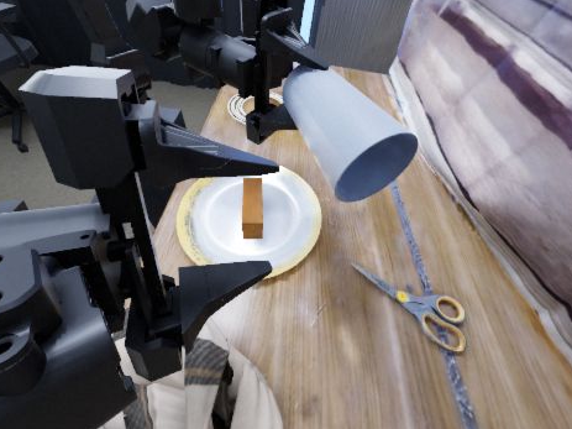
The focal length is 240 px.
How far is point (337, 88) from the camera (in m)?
0.238
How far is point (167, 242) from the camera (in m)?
0.395
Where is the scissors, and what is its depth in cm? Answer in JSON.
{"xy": [419, 305], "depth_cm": 38.3}
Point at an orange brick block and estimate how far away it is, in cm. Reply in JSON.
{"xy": [255, 204], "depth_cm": 40.1}
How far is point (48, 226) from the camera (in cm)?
10.9
